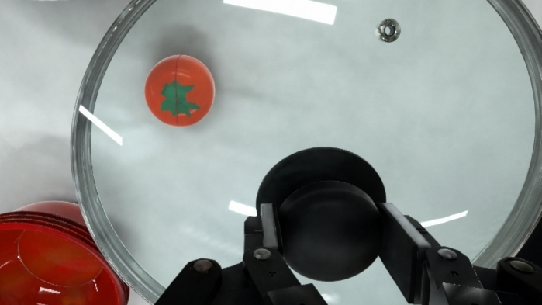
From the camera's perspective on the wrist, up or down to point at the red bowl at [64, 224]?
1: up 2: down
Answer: 2
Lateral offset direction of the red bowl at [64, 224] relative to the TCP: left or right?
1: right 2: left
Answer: 2
